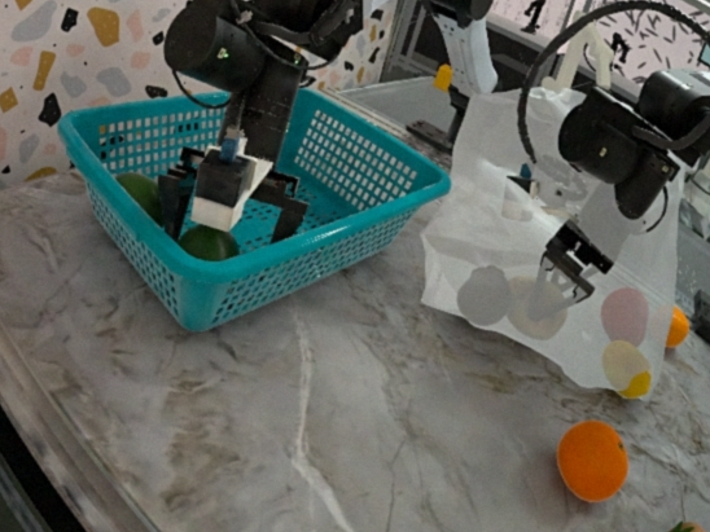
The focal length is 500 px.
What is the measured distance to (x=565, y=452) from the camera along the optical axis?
39.1cm

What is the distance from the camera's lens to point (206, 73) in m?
0.333

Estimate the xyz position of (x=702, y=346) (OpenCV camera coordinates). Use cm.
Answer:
(56.6, 13.8, 67.8)

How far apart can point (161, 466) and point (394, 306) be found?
0.287 metres

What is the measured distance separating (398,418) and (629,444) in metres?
0.274

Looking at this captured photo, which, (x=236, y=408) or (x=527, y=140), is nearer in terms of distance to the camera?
(x=236, y=408)

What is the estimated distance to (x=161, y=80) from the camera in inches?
24.94

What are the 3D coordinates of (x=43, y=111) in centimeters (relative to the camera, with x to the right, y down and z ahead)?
(-36.8, -18.3, 49.7)

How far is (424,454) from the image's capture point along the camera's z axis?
1.264ft

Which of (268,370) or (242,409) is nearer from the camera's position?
(242,409)

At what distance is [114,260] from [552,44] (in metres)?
0.453

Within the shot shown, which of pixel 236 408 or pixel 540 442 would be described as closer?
pixel 236 408

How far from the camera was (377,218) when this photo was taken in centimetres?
42.8

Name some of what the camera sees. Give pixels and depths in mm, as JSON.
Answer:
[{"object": "teal plastic basket", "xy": [189, 310], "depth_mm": 366}, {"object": "large orange", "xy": [590, 451], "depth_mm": 375}]

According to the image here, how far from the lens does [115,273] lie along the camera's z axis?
0.416m

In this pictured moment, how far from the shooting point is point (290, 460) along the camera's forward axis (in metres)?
0.343

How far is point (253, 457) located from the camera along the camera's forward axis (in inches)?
13.14

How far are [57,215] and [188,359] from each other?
221 millimetres
